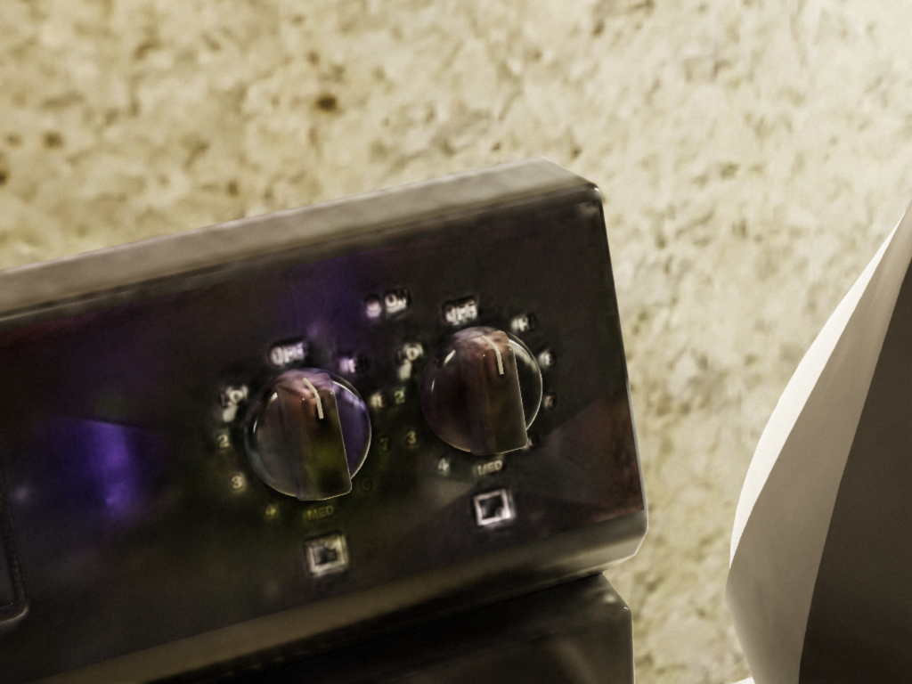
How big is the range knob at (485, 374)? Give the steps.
Real size ≈ 5.1 cm
Edges: (461, 449), (501, 329)
Size in pixels = sqrt((501 - 461)^2 + (449 - 329)^2) = 126 px
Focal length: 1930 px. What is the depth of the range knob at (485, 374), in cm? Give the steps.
Distance from the camera = focal length * real size / size in pixels = 1930 * 5.1 / 126 = 78.1 cm
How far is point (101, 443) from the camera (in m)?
0.731
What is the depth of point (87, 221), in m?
0.802
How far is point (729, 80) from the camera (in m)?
0.893
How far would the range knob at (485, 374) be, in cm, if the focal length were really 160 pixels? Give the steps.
Distance from the camera = focal length * real size / size in pixels = 160 * 5.1 / 126 = 6.5 cm
